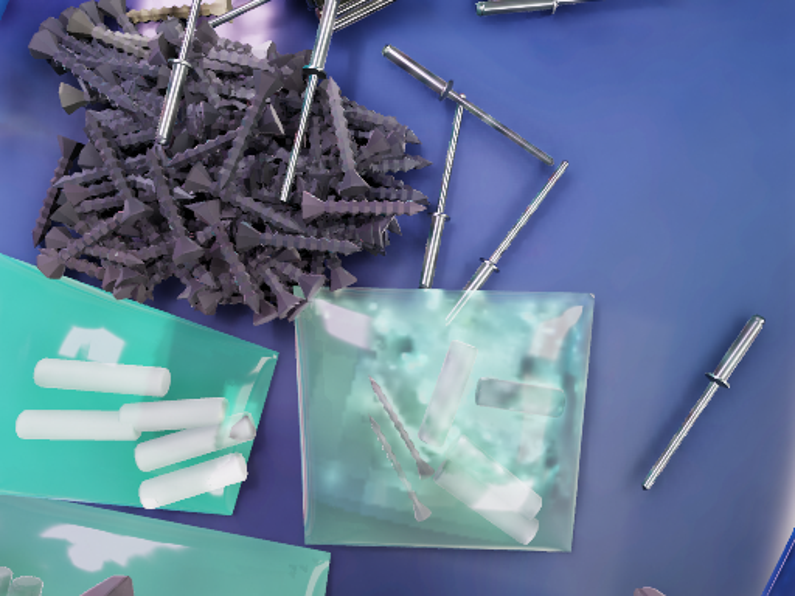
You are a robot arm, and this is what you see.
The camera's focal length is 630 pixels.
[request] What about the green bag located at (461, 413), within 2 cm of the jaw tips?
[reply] no
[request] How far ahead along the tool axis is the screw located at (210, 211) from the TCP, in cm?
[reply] About 5.6 cm.
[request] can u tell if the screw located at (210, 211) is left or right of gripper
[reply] Easy: left.
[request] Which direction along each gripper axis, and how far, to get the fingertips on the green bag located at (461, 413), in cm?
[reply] It's 1.6 cm to the right, 1.4 cm up and 4.0 cm forward in the gripper's frame.
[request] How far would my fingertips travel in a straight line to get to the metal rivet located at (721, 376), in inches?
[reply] 3.7 in.
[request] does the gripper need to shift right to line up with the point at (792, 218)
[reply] yes
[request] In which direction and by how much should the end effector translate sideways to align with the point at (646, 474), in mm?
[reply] About 60 mm to the right, I think.
